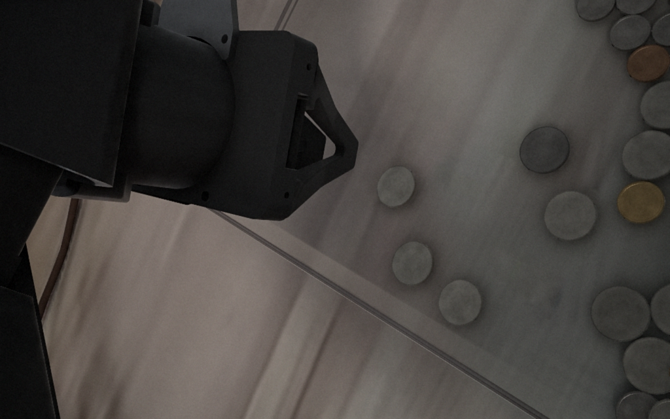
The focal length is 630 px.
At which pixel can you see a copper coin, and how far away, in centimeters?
(654, 68), 30.1 centimeters

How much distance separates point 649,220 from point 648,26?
97 millimetres

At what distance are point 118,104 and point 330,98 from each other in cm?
11.5

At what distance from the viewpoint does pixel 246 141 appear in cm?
22.1

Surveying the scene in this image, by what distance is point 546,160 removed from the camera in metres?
0.319

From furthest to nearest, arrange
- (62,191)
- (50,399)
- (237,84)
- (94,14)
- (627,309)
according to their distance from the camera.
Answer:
(627,309) → (237,84) → (62,191) → (94,14) → (50,399)

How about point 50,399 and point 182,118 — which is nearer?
point 50,399

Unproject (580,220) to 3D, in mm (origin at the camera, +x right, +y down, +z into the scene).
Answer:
(118, 5, 303)

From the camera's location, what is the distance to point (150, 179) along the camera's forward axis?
8.67 inches

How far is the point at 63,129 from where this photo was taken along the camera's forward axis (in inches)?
6.55

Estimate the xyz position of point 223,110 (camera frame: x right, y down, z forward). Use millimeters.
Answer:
(-39, -35, 221)

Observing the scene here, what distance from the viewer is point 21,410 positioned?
13.4 cm

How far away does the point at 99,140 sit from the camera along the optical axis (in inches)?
6.90

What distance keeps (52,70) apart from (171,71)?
0.155 feet

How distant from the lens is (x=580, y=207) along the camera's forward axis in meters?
0.304

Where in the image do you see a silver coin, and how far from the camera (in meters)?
(397,188), 0.364 meters

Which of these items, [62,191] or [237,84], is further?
[237,84]

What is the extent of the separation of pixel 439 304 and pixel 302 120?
0.449 ft

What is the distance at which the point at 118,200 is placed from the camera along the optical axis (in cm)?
21.5
